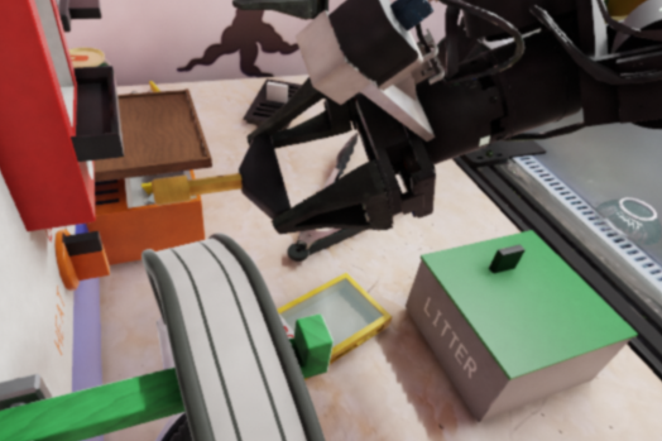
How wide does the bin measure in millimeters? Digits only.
148
